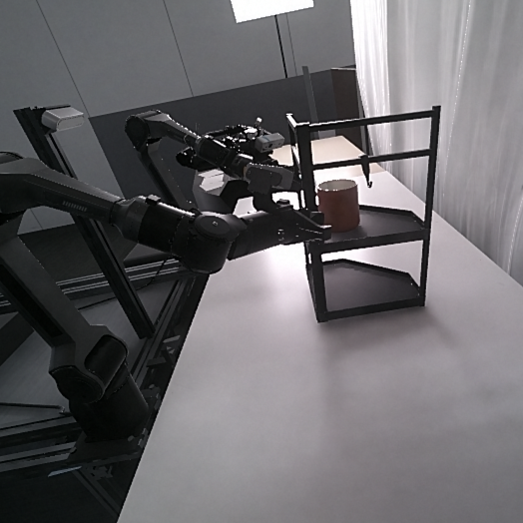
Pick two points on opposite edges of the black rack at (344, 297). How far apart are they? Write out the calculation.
Physical size ≈ 37.2 cm
Edges: (364, 117), (375, 312)
Size in pixels = √((375 - 364)² + (312 - 117)²) = 195 px
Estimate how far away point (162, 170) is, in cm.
95.1
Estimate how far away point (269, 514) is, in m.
0.423
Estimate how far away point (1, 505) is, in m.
0.840
